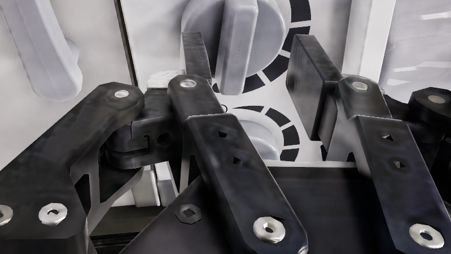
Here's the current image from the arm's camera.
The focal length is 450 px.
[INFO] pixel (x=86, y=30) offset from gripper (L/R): 6.2 centimetres to the left.
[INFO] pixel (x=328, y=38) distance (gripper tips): 4.3 centimetres.
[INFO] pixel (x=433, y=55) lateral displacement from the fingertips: 8.9 centimetres to the right.
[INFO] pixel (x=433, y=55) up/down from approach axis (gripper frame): 1.3 centimetres down.
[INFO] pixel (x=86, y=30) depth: 18.6 centimetres.
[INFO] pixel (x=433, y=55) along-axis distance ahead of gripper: 2.9 centimetres.
